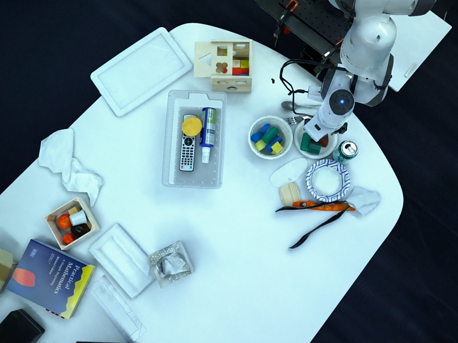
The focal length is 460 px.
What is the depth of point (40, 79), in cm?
248.1
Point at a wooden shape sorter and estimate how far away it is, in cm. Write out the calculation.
Position in the image: (222, 78)
Edges: (194, 65), (252, 66)
Span in pixels = √((252 - 194)² + (66 - 65)²) = 58 px
Actual span ≈ 19.6 cm
Depth = focal length × actual span / span in pixels = 460 × 19.6 / 58 = 155.4 cm
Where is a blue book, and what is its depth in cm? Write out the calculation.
Position in the image: (44, 269)
Edges: (18, 263), (83, 294)
Span in pixels = √((83 - 18)² + (294 - 263)²) = 72 px
Actual span ≈ 24.6 cm
Depth = focal length × actual span / span in pixels = 460 × 24.6 / 72 = 157.2 cm
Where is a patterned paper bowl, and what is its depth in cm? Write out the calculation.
Position in the image: (323, 181)
Edges: (312, 165), (343, 196)
Span in pixels = √((343 - 312)² + (196 - 165)²) = 44 px
Actual span ≈ 15.0 cm
Depth = focal length × actual span / span in pixels = 460 × 15.0 / 44 = 156.8 cm
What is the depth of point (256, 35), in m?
2.493
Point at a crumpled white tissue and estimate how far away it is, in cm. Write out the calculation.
Position in the image: (358, 198)
Edges: (352, 191), (373, 207)
Span in pixels = √((373 - 352)² + (207 - 191)²) = 26 px
Actual span ≈ 8.7 cm
Depth = focal length × actual span / span in pixels = 460 × 8.7 / 26 = 153.9 cm
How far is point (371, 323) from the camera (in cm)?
223.9
